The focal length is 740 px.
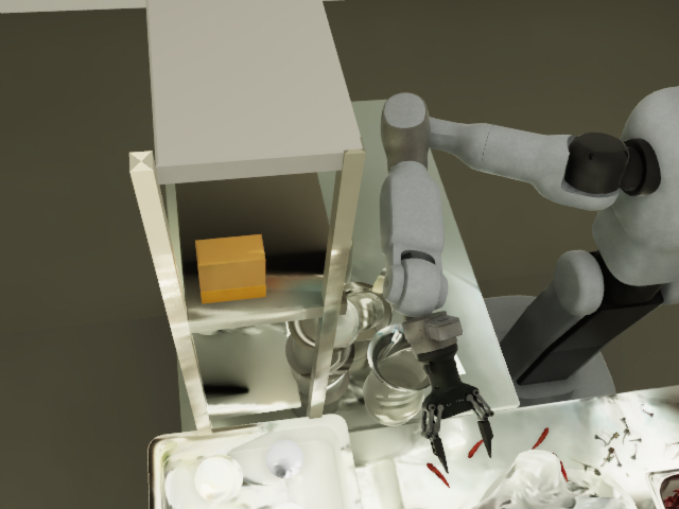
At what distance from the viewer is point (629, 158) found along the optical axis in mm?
1278

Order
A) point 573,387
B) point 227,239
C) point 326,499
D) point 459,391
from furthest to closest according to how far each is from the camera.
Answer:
point 573,387 > point 326,499 > point 459,391 > point 227,239

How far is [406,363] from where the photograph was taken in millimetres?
1453

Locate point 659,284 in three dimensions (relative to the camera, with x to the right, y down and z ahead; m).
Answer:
(0.673, 0.064, 1.559)

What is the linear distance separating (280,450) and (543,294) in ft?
2.626

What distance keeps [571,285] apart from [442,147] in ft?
1.489

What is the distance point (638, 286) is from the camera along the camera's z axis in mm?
1549

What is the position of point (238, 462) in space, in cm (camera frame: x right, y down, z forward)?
(-18.9, 39.0, 138.6)

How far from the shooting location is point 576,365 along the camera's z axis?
2.004m

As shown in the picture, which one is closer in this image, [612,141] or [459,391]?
[459,391]

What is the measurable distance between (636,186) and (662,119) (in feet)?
0.400

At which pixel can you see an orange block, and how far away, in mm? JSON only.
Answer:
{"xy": [232, 255], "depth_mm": 987}

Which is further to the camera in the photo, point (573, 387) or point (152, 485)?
point (573, 387)

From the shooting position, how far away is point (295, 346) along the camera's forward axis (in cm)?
127.2

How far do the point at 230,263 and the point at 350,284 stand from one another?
0.541 m

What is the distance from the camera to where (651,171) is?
127.0cm

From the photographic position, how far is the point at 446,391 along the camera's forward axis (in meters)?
1.178

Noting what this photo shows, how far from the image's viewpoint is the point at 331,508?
4.433 feet
